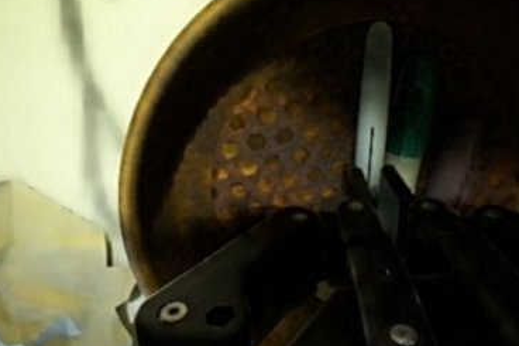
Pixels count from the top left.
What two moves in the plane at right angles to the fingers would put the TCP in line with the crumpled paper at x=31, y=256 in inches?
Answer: left 7.3 in, then down 2.6 in
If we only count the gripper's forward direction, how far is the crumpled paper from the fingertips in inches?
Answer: 1.9 in
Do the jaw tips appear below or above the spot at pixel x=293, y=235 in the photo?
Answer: above
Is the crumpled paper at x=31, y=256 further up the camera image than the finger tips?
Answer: no
